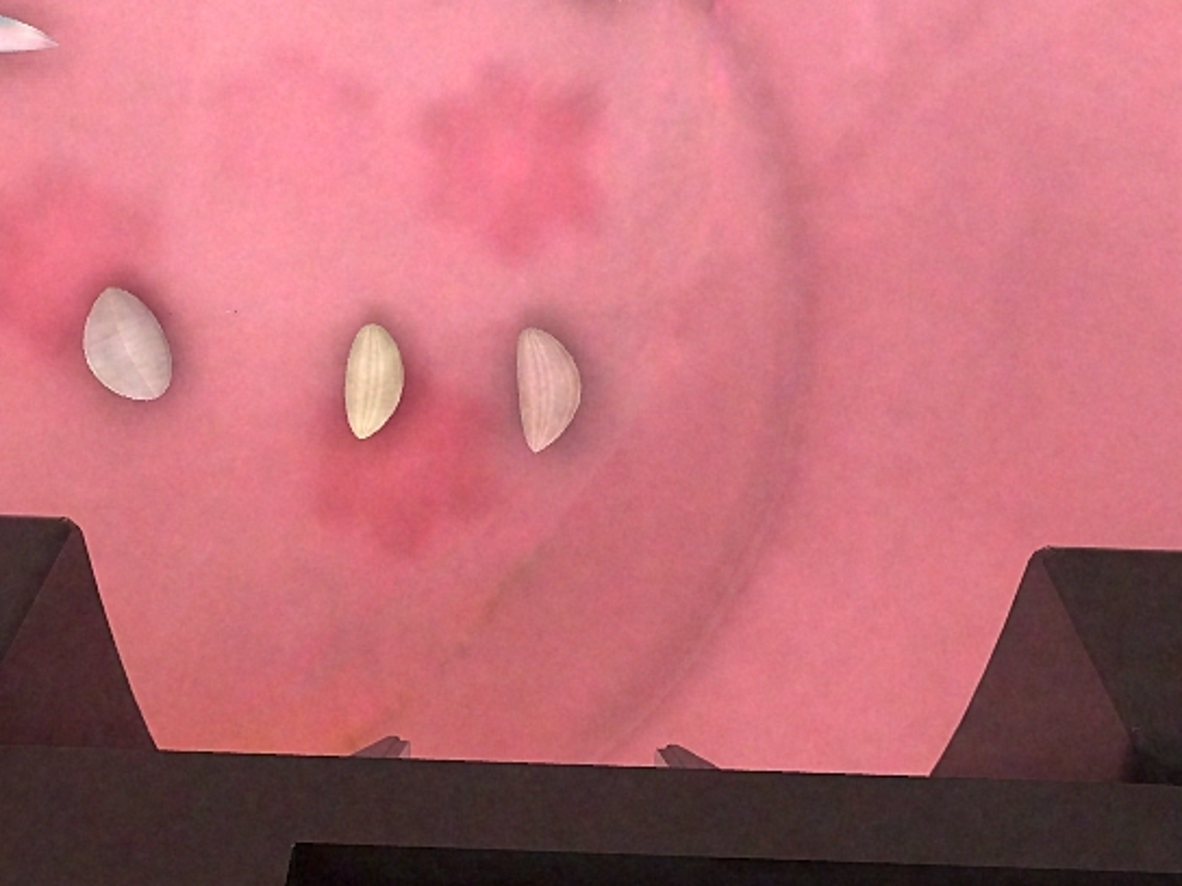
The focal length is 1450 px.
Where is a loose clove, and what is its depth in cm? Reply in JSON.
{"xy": [129, 368], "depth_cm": 28.2}
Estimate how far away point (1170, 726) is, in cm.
4.5
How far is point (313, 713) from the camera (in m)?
0.29
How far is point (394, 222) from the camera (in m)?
0.29
